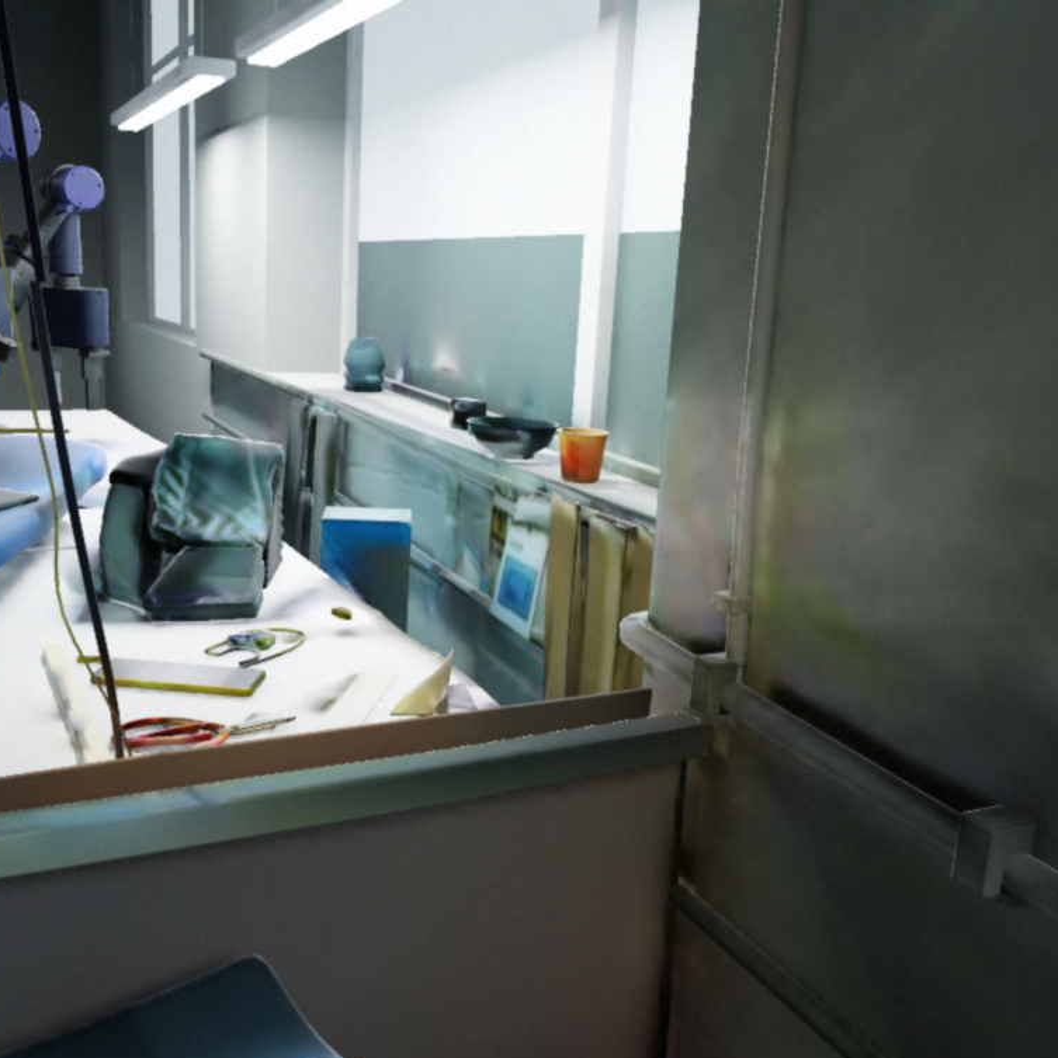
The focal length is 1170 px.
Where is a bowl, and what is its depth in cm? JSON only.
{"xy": [526, 437], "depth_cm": 181.1}
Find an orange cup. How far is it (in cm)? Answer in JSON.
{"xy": [580, 441], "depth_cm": 164.1}
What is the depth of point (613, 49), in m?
1.720
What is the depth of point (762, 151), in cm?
92.0
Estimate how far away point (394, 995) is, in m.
0.932
